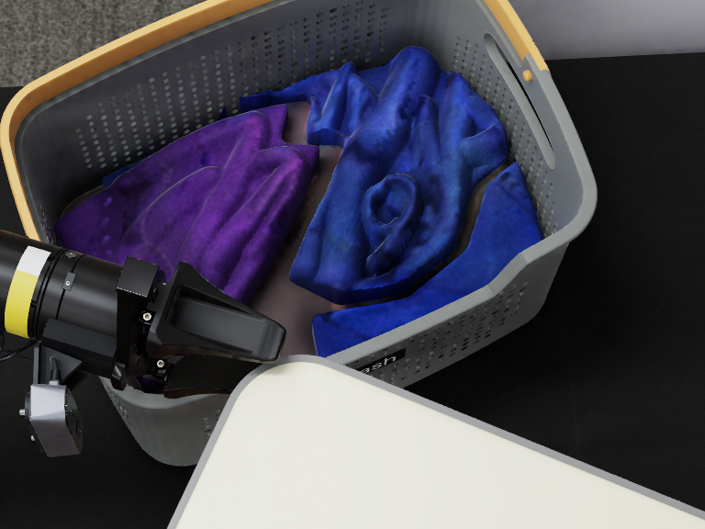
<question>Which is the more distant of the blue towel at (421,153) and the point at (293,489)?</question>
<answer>the blue towel at (421,153)</answer>
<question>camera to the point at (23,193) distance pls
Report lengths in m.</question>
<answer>1.42 metres</answer>
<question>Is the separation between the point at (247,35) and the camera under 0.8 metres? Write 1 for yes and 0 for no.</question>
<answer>0</answer>
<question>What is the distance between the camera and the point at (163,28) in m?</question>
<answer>1.47 metres</answer>
